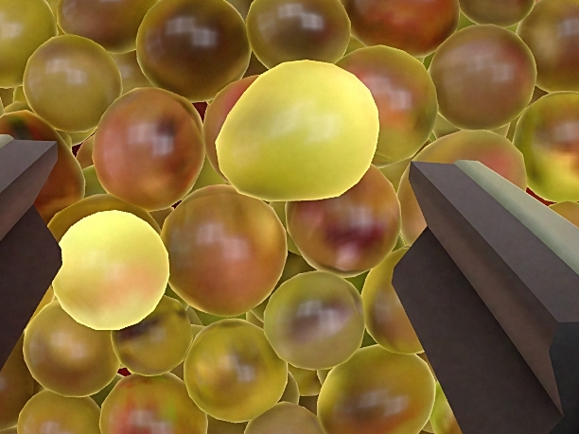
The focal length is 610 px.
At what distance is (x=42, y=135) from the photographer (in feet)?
0.570

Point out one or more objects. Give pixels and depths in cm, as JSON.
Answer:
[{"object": "jujube", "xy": [330, 138], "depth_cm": 13.6}]

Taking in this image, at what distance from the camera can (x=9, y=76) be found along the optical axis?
18.2 cm

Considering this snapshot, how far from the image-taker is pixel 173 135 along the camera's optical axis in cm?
17.1

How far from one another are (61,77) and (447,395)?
0.480ft

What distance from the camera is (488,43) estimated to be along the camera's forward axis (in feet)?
0.557

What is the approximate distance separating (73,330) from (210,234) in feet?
0.165

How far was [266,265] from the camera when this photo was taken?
0.567 ft

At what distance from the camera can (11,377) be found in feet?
0.564

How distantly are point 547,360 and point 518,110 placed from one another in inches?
5.53

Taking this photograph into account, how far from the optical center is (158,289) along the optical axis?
14.9 centimetres

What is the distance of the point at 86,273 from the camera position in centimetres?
13.8

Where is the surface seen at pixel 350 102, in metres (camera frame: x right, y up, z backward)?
(0.014, 0.026, -0.138)

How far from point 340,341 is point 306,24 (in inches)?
3.56

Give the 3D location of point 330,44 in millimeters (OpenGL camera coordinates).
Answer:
(13, 51, -175)
